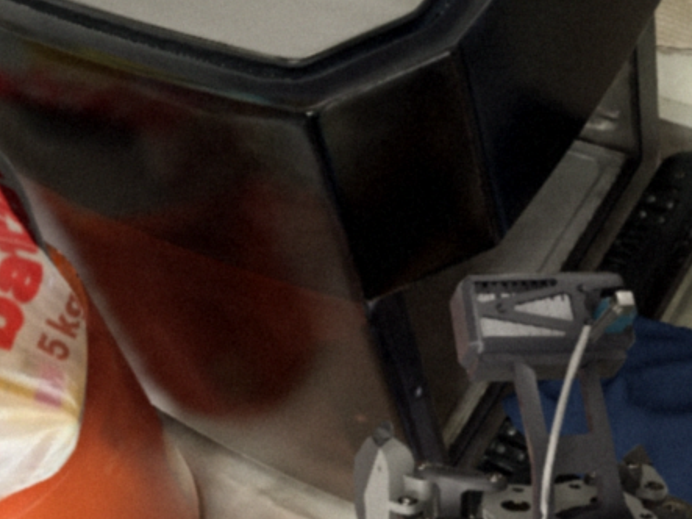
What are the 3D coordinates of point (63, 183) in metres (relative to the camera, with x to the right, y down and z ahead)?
(-0.151, -0.040, 0.740)

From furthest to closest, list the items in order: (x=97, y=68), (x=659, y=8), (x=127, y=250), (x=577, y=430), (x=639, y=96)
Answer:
1. (x=659, y=8)
2. (x=639, y=96)
3. (x=577, y=430)
4. (x=127, y=250)
5. (x=97, y=68)

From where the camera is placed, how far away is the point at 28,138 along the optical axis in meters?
0.725

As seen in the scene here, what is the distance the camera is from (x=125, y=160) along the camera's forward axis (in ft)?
2.219

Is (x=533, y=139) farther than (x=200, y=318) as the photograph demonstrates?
No

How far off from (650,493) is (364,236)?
0.564 feet

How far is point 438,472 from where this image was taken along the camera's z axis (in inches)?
24.18

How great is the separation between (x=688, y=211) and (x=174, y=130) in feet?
1.389

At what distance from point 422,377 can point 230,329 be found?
0.352 ft

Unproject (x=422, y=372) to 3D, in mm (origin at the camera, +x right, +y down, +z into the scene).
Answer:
(41, 61, 756)

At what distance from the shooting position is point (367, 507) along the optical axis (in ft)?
2.138

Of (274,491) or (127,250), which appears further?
(274,491)

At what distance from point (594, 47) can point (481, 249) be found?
0.114m

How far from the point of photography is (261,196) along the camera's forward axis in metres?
0.637

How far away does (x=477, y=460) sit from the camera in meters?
0.872

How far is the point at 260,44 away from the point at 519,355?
0.172 m

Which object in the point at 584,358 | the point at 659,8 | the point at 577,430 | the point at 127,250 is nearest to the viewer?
the point at 584,358

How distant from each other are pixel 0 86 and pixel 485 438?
36.9cm

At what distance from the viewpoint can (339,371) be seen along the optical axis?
0.737 meters

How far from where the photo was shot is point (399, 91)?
583 mm

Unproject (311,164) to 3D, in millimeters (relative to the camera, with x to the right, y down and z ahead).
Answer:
(-15, -40, 600)

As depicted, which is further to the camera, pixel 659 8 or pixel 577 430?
pixel 659 8

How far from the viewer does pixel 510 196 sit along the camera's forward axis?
666 mm
